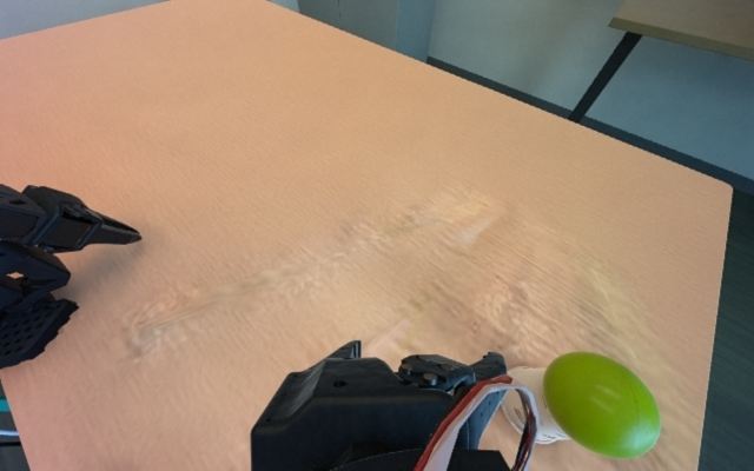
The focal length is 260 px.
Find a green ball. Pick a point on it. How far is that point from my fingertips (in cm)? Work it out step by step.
Where the fingertips would meet: at (382, 344), depth ≈ 17.4 cm
Green ball: at (594, 397), depth ≈ 16.1 cm
Ahead = object depth − fingertip depth = 16.1 − 17.4 = -1.3 cm
Right of the fingertips ≈ 13.1 cm
Down from the fingertips ≈ 2.7 cm
Distance = √(ahead² + right² + down²) = √((-1.3)² + 13.1² + 2.7²) = 13.4 cm
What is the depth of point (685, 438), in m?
0.24
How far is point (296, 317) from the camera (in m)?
0.29
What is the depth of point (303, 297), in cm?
30.5
